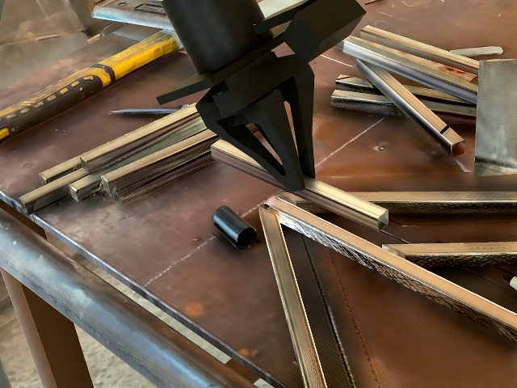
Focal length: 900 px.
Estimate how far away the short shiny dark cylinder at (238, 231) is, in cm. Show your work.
Physical size ≈ 3.7 cm
Edges: (216, 210), (252, 244)
Size in pixels = sqrt((252 - 216)^2 + (244 - 210)^2) = 50 px
Depth = focal length * physical size / size in pixels = 900 * 3.7 / 50 = 66.6 cm
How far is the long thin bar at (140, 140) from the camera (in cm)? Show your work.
Physical size ≈ 1.6 cm
Edges: (136, 130), (144, 147)
Size in pixels = sqrt((144 - 136)^2 + (147 - 130)^2) = 19 px
Depth = focal length * physical size / size in pixels = 900 * 1.6 / 19 = 75.8 cm
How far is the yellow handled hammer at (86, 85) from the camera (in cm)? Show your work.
Physical size ≈ 2.7 cm
Edges: (79, 71), (92, 96)
Size in pixels = sqrt((92 - 79)^2 + (96 - 71)^2) = 28 px
Depth = focal length * physical size / size in pixels = 900 * 2.7 / 28 = 86.8 cm
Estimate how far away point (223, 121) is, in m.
0.609
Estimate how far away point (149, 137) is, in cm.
73.4
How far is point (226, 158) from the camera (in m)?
0.660
